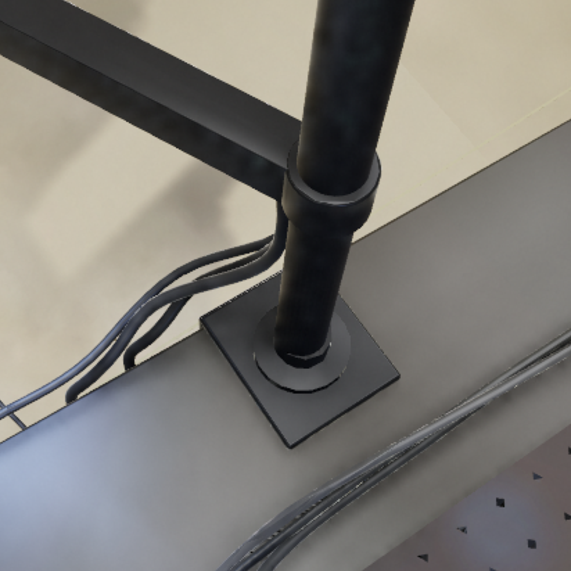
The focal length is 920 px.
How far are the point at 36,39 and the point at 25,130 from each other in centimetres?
124.7

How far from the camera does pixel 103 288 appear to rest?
1.430 metres

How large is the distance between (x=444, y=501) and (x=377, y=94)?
0.867 feet

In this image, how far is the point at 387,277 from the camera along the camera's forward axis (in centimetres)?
53.8

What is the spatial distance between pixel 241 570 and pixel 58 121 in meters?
1.261

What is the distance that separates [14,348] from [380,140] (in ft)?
2.301

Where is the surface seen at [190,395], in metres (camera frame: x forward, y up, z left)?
(0.497, -0.060, 0.052)

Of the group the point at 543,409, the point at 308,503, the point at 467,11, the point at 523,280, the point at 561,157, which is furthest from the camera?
the point at 467,11

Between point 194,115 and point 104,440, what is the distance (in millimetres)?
206

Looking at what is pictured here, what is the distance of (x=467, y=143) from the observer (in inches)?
63.04

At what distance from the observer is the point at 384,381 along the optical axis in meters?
0.498

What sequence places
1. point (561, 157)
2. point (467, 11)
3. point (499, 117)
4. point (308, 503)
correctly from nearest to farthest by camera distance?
point (308, 503)
point (561, 157)
point (499, 117)
point (467, 11)

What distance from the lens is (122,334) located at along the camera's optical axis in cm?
47.8

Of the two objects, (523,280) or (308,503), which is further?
(523,280)

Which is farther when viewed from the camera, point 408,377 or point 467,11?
point 467,11

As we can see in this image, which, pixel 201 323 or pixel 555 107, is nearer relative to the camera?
pixel 201 323

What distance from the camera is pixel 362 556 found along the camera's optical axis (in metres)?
0.464

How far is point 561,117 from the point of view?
5.384 ft

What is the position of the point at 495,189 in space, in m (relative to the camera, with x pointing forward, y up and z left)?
(0.571, 0.060, -0.131)

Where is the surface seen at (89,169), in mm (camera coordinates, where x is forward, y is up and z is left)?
(1525, 191, 325)

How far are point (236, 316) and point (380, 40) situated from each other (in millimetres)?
267

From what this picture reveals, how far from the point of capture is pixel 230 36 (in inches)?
65.76

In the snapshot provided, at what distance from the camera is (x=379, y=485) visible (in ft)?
1.579
